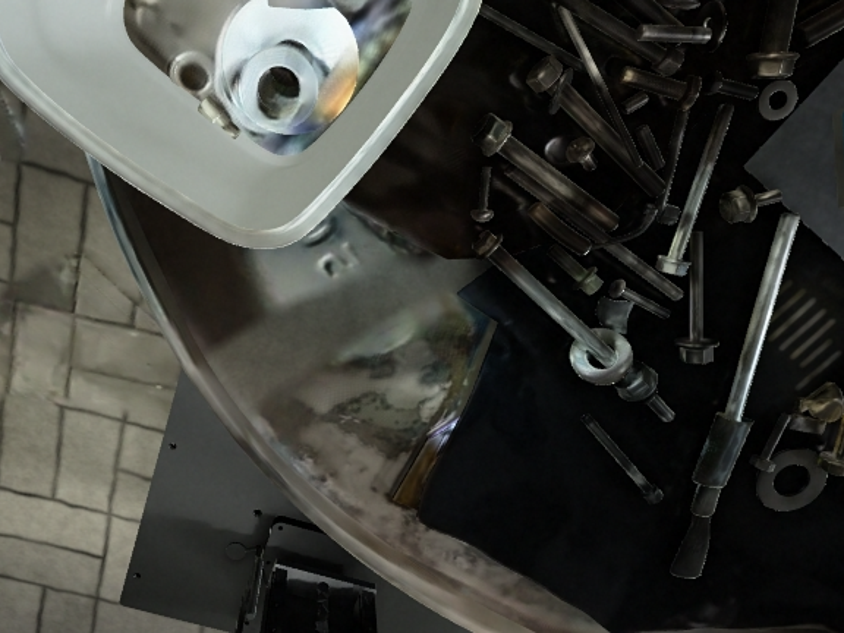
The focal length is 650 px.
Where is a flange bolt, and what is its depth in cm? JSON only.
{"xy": [774, 62], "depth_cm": 20.6}
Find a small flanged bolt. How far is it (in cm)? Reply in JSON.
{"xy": [588, 280], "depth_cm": 23.0}
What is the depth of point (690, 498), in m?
0.272
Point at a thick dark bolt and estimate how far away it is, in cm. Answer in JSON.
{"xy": [664, 88], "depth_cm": 21.3}
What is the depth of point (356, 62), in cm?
20.8
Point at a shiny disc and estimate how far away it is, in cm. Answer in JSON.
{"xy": [331, 60], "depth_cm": 20.8}
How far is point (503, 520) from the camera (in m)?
0.273
